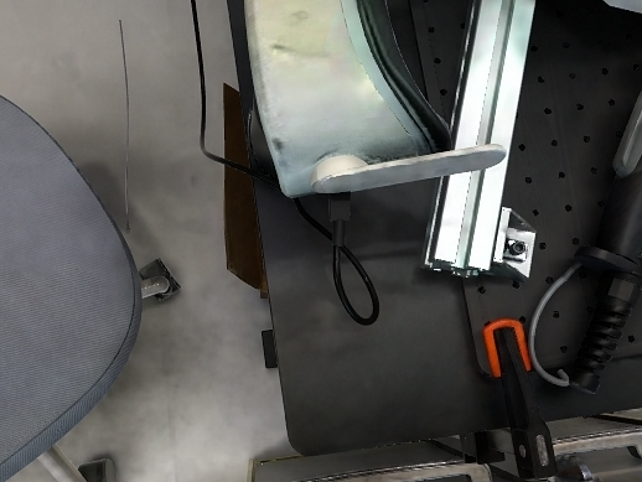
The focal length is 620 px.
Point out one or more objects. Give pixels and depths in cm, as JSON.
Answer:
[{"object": "headset", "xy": [353, 91], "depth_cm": 31.5}, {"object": "enabling switch", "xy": [640, 224], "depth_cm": 42.6}]

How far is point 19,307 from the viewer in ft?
2.153

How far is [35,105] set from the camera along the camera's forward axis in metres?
1.171

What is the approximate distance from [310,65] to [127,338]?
463 millimetres

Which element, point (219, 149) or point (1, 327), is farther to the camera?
point (219, 149)

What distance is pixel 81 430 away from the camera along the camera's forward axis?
41.83 inches

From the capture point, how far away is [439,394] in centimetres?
44.2

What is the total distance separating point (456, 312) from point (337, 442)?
0.128 meters

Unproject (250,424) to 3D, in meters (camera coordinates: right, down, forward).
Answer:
(-0.126, 0.332, 1.093)

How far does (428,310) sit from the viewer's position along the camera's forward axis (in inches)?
17.87

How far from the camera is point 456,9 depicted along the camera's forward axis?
49.2 centimetres

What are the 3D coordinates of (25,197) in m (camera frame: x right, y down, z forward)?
(-0.332, -0.048, 0.686)

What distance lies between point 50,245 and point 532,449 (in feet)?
1.758

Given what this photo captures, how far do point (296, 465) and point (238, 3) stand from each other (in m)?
0.743

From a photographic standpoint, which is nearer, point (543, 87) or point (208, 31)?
point (543, 87)

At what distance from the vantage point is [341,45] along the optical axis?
1.043 feet

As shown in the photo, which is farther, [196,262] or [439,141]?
[196,262]

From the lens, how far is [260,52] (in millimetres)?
320
